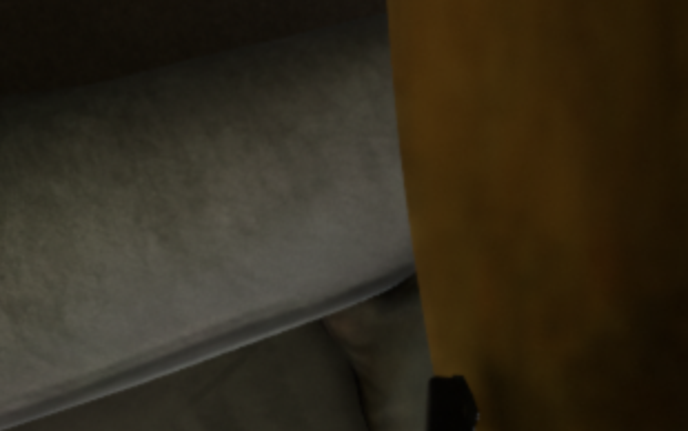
pixel (429, 145) distance from viewpoint - 17.0 centimeters.
which farther pixel (449, 227) or pixel (169, 385) - Pixel (169, 385).
camera range to pixel (271, 285) - 76.6 centimeters.
